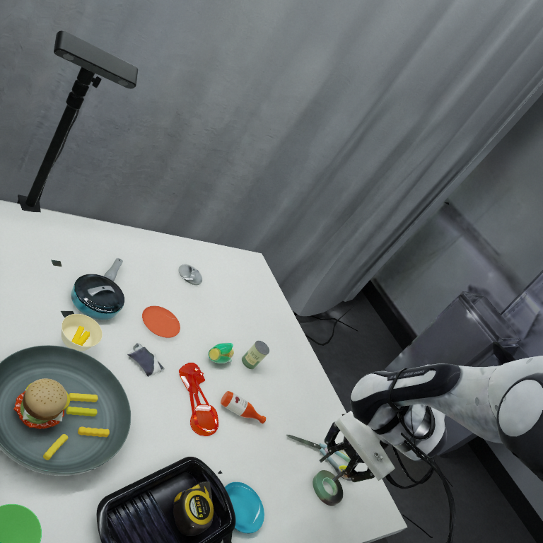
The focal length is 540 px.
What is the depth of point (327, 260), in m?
2.83
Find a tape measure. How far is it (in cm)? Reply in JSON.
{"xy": [200, 513], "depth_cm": 91.9}
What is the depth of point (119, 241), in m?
1.38
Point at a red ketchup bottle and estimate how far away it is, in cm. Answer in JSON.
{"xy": [246, 411], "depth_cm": 118.0}
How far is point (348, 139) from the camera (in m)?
2.22
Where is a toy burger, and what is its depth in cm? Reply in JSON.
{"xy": [44, 399], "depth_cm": 86.3}
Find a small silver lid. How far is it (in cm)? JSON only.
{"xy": [193, 274], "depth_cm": 143.8}
